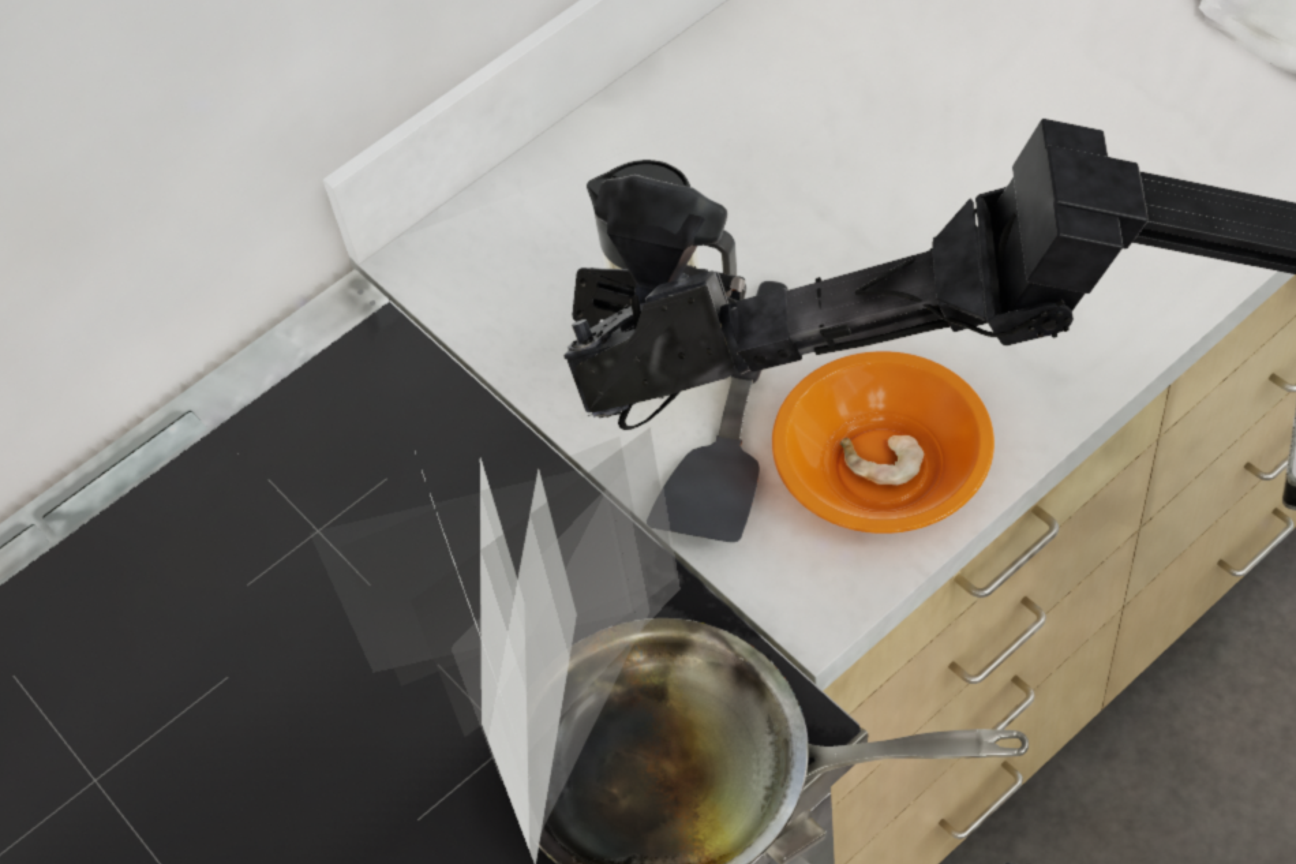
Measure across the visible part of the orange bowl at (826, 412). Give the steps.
Real size ≈ 17.1 cm
Edge pixels: (772, 442), (994, 442)
Size in pixels = 994 - 772 = 222 px
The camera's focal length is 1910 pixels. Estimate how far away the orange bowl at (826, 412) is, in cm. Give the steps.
Distance from the camera = focal length × real size / size in pixels = 1910 × 17.1 / 222 = 147.1 cm
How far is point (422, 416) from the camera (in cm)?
161.8
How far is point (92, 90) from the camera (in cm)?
143.0
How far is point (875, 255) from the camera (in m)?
1.657
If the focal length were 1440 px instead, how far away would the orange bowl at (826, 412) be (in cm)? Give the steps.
Distance from the camera = focal length × real size / size in pixels = 1440 × 17.1 / 222 = 110.9 cm
